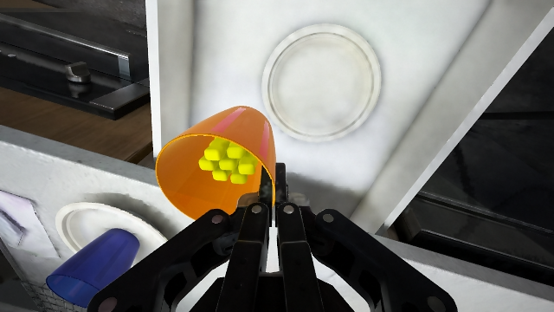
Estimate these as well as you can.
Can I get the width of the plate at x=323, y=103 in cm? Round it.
18 centimetres
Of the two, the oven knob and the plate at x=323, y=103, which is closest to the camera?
the plate
